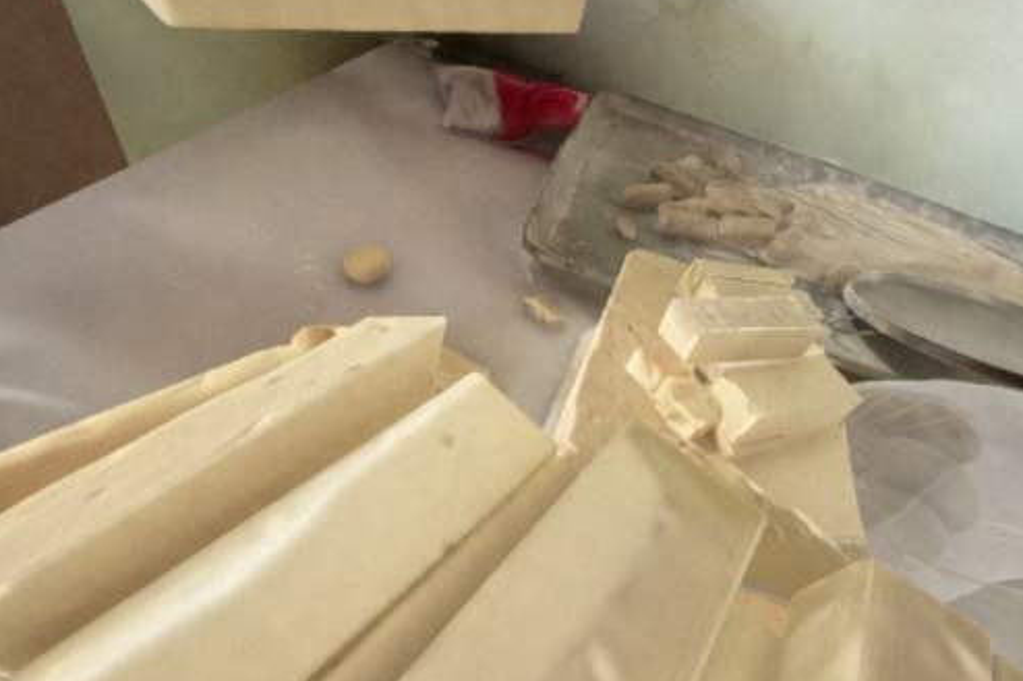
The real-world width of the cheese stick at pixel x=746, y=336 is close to 22 millimeters.
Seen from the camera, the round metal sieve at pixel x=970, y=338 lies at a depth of 418 millimeters.
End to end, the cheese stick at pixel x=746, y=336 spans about 54 millimeters.
